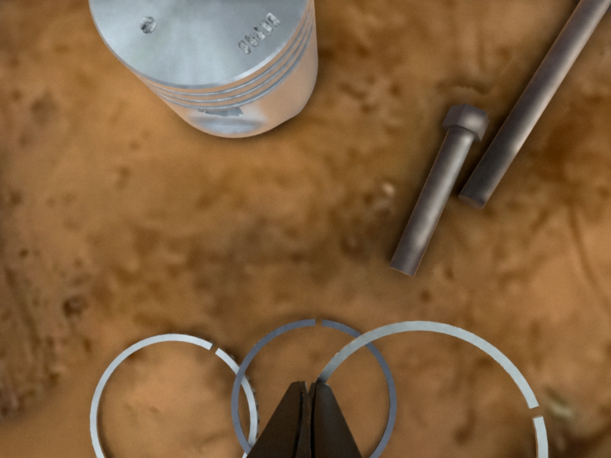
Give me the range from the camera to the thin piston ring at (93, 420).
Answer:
13.6 centimetres
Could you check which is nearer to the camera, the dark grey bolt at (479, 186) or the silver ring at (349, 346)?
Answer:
the silver ring
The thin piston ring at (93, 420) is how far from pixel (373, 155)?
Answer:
12.6 centimetres
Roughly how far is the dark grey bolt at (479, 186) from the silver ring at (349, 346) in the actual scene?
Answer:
6.6 centimetres
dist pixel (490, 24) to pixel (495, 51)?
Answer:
1.0 centimetres
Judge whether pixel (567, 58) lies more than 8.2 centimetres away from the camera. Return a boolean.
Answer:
true
